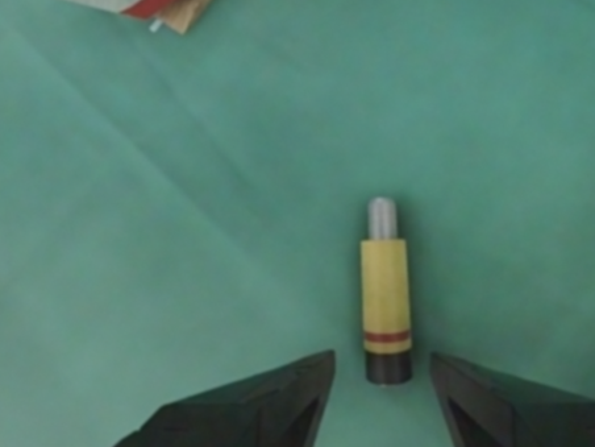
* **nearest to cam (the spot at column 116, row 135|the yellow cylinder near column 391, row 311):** the yellow cylinder near column 391, row 311
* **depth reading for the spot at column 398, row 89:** 158 mm
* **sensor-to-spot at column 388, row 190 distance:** 155 mm
